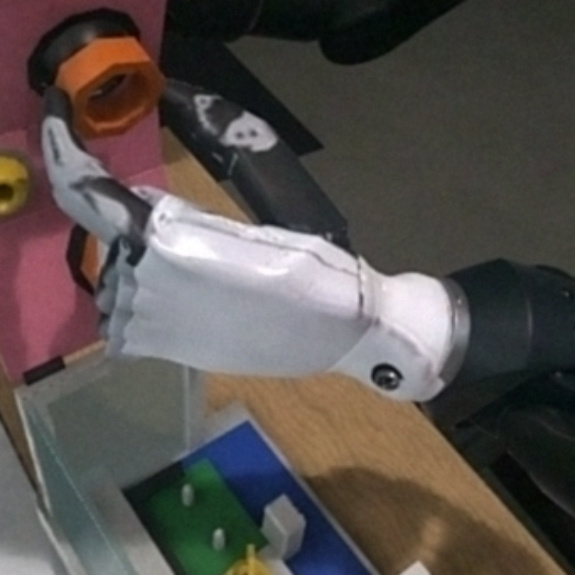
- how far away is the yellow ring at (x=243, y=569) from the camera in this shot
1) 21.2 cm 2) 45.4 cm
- 2
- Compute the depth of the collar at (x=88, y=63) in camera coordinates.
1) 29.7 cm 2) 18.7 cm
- 1
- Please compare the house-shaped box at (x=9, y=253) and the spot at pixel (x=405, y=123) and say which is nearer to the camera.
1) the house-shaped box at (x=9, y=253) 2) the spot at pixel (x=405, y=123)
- 1
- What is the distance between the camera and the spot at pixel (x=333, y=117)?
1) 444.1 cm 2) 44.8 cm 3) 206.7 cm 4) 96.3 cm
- 3
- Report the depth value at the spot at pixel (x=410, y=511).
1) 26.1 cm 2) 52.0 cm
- 2
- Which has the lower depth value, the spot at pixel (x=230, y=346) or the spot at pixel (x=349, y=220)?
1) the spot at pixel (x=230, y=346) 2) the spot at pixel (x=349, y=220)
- 1
